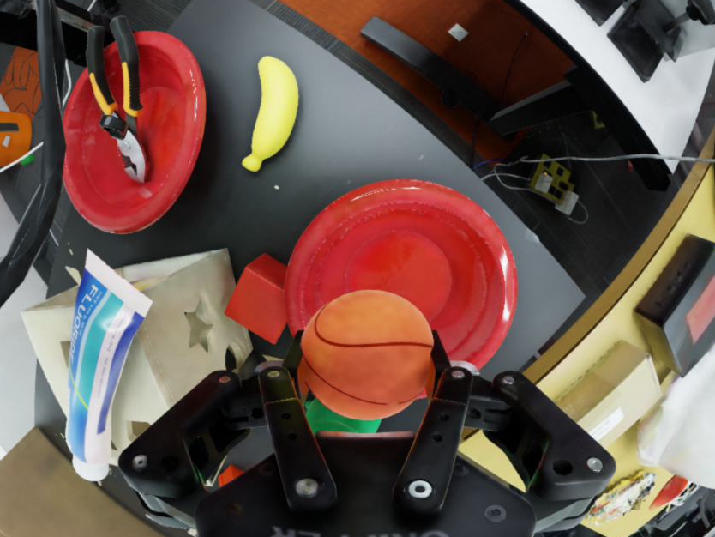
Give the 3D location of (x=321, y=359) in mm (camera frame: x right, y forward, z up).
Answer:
(-14, 125, -36)

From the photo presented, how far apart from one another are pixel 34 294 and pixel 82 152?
139.1cm

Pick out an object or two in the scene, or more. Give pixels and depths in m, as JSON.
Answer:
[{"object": "black clamp", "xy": [654, 30], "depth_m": 0.203}, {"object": "black box", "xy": [687, 287], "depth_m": 0.200}, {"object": "toothpaste tube", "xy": [94, 347], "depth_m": 0.129}, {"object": "orange basketball toy", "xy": [371, 341], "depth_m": 0.122}, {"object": "pliers", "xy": [126, 51], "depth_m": 0.172}]

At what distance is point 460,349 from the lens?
0.255 metres

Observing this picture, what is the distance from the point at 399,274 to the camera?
0.277 metres

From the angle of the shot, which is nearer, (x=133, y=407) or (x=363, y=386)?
(x=363, y=386)

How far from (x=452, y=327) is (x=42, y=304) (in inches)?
13.56

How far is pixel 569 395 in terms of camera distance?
26.9 cm

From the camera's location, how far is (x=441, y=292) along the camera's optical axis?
11.07 inches

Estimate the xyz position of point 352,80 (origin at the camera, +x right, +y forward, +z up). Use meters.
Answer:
(-0.005, 0.238, 0.154)

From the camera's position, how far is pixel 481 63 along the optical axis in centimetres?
84.5

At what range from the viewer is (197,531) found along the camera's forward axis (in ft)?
0.176

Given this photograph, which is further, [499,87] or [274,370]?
[499,87]

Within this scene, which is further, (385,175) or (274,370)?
(385,175)

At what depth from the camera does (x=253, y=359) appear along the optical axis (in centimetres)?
29.8

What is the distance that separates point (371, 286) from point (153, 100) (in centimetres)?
27.3

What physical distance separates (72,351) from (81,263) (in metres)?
0.238

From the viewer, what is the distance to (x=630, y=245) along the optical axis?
37.95 inches
